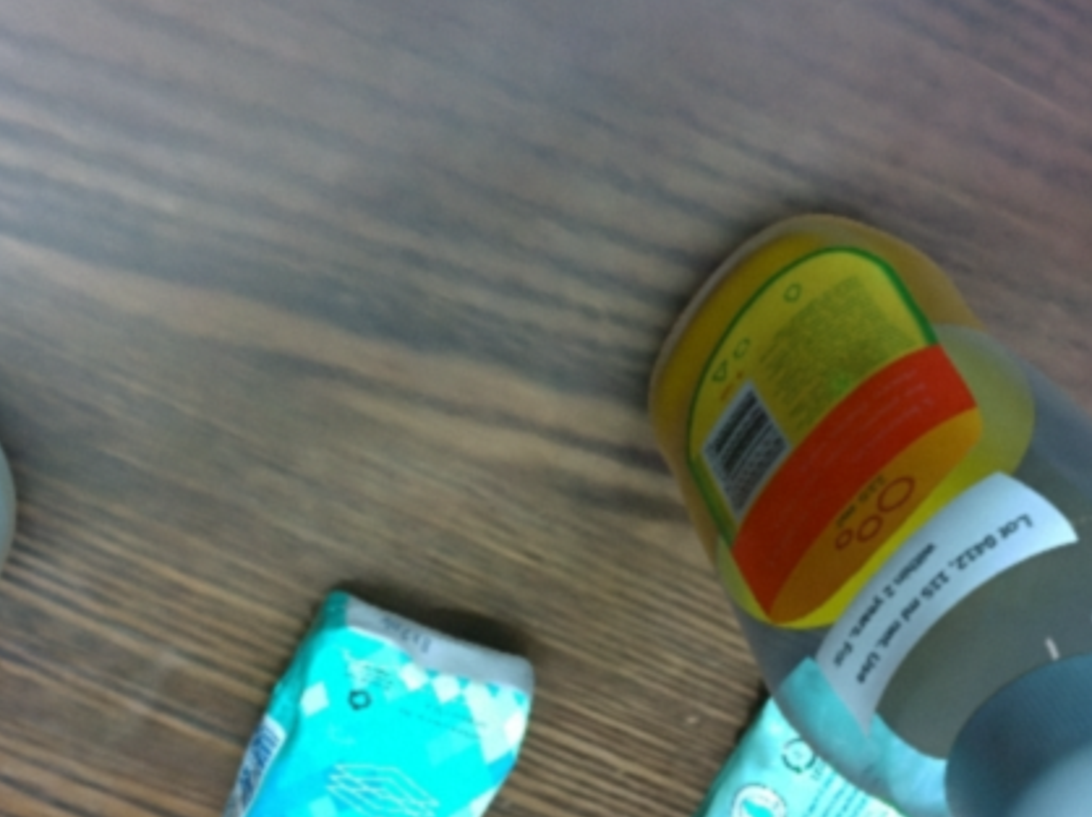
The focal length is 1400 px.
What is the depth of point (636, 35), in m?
0.26
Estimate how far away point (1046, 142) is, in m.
0.27
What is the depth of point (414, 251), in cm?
27.9
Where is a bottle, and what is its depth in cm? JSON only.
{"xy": [928, 585], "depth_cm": 17.4}
